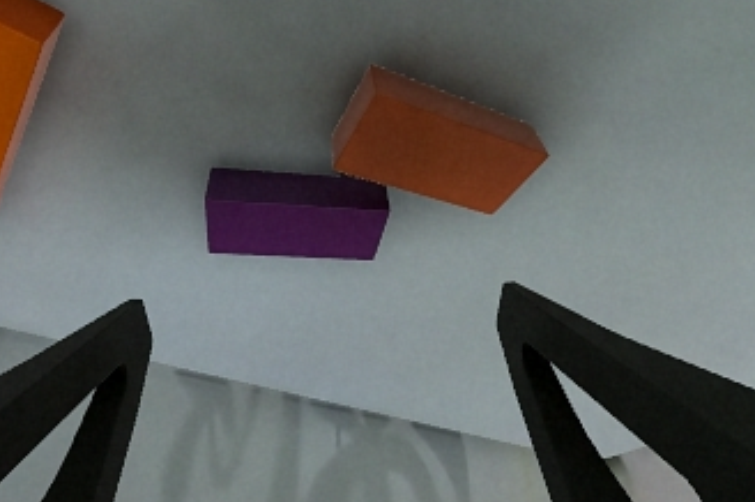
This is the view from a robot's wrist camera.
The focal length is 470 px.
<question>Roughly how long would you say the purple block near [240, 196] is? Reply in plain English.</question>
<answer>The length of the purple block near [240, 196] is about 2.3 inches.</answer>
